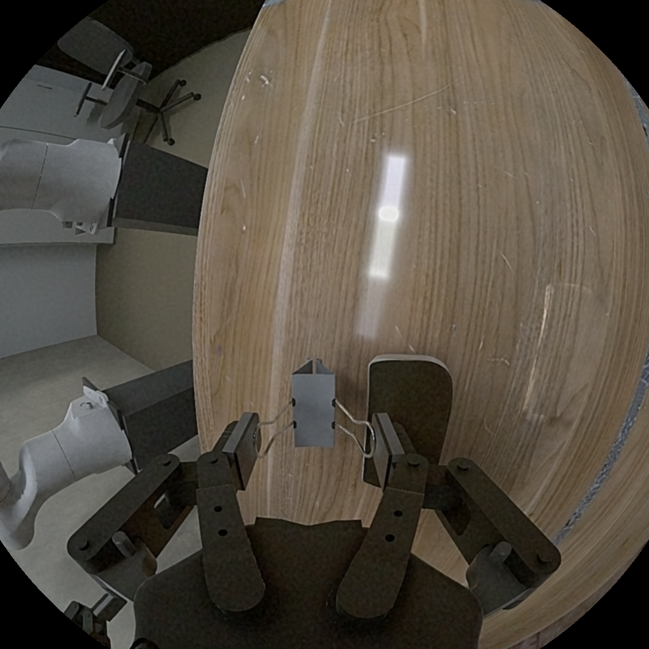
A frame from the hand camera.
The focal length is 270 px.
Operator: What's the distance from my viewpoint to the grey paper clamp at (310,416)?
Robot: 154 mm
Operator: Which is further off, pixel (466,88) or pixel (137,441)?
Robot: pixel (137,441)
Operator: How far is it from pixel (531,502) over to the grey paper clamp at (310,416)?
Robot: 243 mm
